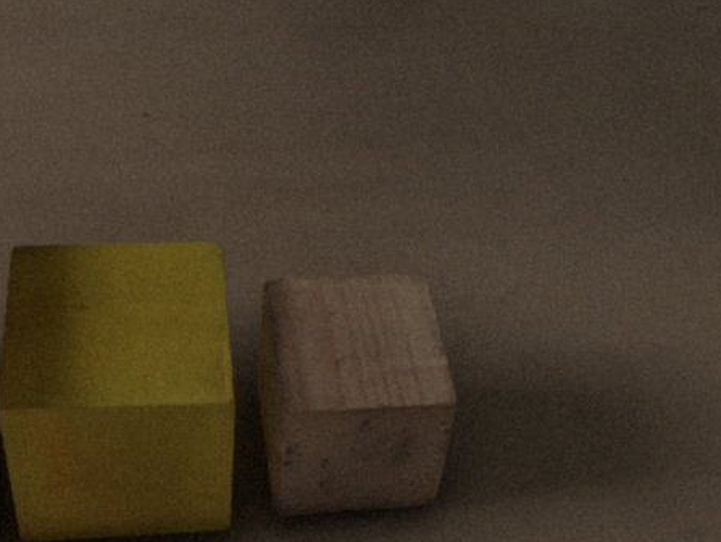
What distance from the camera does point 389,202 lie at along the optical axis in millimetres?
458

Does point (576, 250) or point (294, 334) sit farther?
point (576, 250)

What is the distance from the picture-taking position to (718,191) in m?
0.482

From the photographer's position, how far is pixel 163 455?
1.039 feet

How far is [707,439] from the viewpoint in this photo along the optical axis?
1.277ft

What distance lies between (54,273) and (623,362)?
196mm

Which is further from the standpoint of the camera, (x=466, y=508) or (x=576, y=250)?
(x=576, y=250)

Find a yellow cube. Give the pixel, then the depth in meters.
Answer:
(155, 425), 0.307 meters

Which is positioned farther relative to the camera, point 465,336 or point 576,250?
point 576,250

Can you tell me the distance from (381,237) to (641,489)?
0.438 ft

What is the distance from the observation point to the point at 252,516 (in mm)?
352

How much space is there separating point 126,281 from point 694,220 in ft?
0.787

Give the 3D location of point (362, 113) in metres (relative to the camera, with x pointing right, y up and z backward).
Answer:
(0.001, 0.066, -0.497)

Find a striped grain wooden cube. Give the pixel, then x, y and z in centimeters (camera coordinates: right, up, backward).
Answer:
(342, 375), at (-0.5, -2.9, -32.8)

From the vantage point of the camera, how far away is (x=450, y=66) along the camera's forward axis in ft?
1.730

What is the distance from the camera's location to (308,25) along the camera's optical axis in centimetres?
54.1

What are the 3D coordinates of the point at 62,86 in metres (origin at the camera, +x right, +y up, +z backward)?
(-0.125, 0.077, -0.492)

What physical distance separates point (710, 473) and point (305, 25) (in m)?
0.275

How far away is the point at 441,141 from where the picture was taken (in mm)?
489
